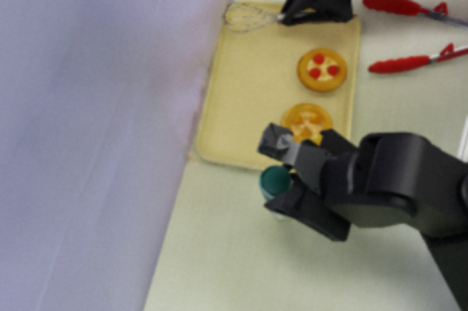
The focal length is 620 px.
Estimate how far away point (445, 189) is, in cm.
54.7
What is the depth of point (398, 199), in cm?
54.2
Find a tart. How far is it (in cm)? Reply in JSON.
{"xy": [318, 75], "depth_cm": 90.2}
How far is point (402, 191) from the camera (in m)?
0.535
